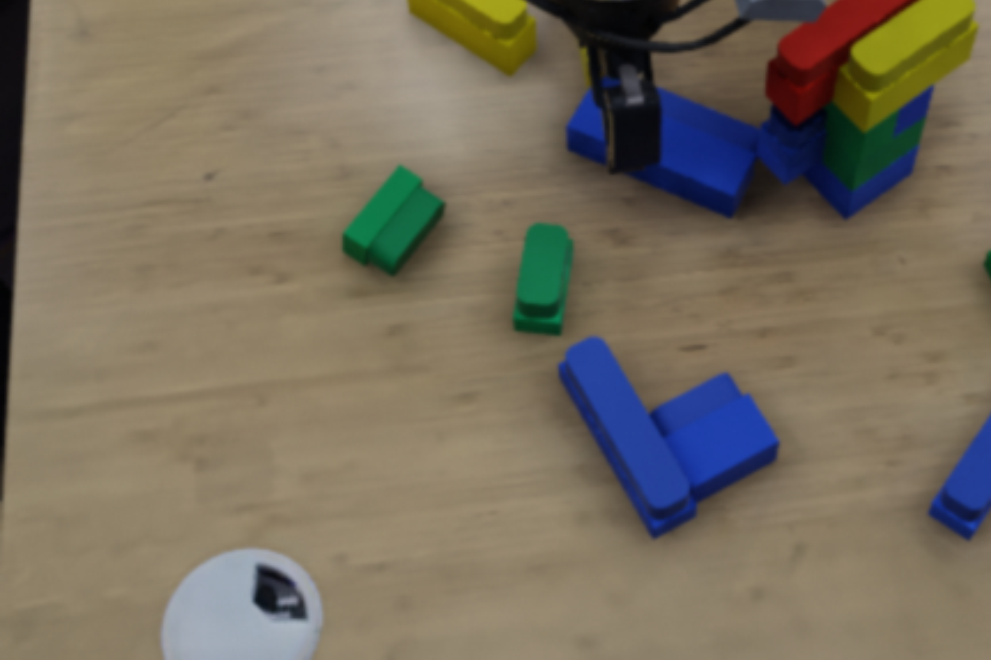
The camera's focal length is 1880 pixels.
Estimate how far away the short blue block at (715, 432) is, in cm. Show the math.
Physical size ~ 6.4 cm
Endpoints: (692, 388), (740, 478)
Apparent size = sqrt((740 - 692)**2 + (478 - 388)**2) = 102 px
Depth = focal length * physical size / apparent size = 1880 * 6.4 / 102 = 118.0 cm
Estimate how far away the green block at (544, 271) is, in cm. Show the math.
Physical size ~ 7.1 cm
Endpoints: (535, 333), (552, 225)
Apparent size = sqrt((552 - 535)**2 + (333 - 225)**2) = 109 px
Depth = focal length * physical size / apparent size = 1880 * 7.1 / 109 = 122.5 cm
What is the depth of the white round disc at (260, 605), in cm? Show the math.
Physical size ~ 8.7 cm
Endpoints: (170, 605), (316, 605)
Apparent size = 316 - 170 = 146 px
Depth = focal length * physical size / apparent size = 1880 * 8.7 / 146 = 112.0 cm
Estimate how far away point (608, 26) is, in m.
1.006
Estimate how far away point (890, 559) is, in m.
1.175
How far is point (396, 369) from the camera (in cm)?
122.5
